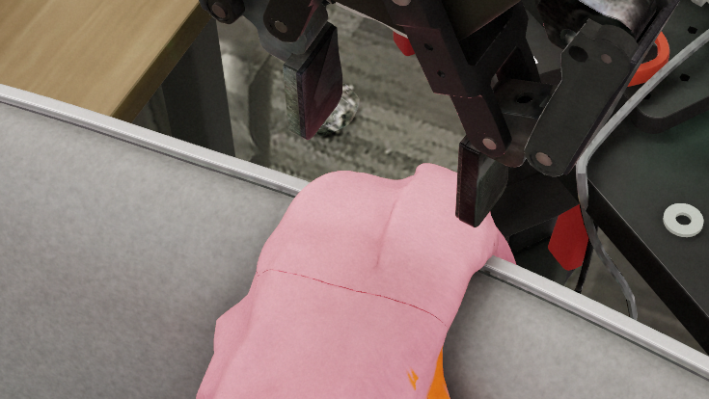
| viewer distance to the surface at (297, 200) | 42.3 cm. |
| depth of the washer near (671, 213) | 60.6 cm. |
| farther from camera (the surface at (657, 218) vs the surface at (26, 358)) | The surface at (657, 218). |
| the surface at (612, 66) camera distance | 28.3 cm. |
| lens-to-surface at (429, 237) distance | 41.5 cm. |
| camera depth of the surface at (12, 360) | 49.6 cm. |
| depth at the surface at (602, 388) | 41.4 cm. |
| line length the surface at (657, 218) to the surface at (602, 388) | 21.1 cm. |
